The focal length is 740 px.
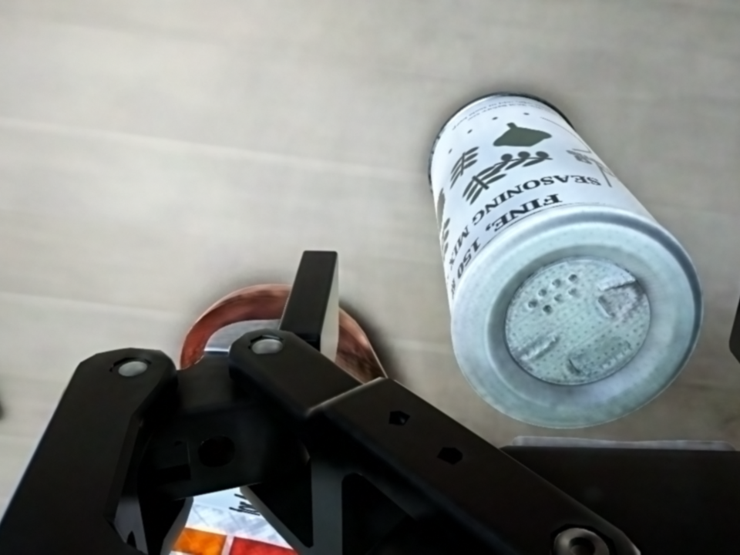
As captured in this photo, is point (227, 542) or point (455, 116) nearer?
point (455, 116)

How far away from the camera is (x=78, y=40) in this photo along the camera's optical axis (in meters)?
0.232

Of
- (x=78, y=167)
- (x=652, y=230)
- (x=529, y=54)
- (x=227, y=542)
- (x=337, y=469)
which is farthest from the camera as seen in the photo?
(x=227, y=542)

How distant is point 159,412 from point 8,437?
9.06 inches

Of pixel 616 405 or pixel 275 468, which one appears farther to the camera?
pixel 616 405

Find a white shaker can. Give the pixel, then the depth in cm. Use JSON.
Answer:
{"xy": [586, 277], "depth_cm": 14.1}

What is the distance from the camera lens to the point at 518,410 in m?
0.153

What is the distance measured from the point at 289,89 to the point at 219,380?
0.474ft

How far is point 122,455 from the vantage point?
0.089m

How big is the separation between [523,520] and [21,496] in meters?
0.054

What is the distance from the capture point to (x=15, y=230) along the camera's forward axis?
0.260 meters

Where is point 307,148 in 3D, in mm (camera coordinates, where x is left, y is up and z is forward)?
(20, 43, 244)

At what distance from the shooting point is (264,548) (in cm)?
27.6

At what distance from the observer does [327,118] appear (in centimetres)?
23.9

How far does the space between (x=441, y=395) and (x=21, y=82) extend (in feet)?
0.591

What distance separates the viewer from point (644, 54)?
8.94 inches

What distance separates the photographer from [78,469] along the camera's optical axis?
8.7 centimetres

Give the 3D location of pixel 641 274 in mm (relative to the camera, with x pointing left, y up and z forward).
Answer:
(-52, 1, 140)
